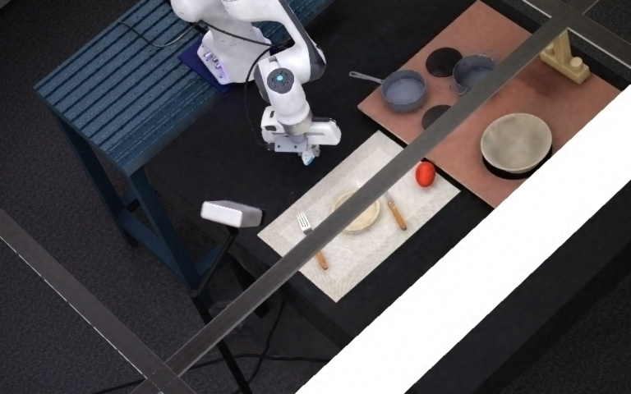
How much is the distance from the beige bowl at x=522, y=135 to the red tomato at x=428, y=168? (Unit: m)
0.26
How far off is the beige bowl at x=522, y=135 from whoever took this picture? (Unit: m)
4.36
Distance of the red tomato at x=428, y=168 from camera < 3.3 m? (yes/no)
No.
does the point at x=283, y=178 exceed 2.7 m in distance from the camera
(yes/no)
Yes.
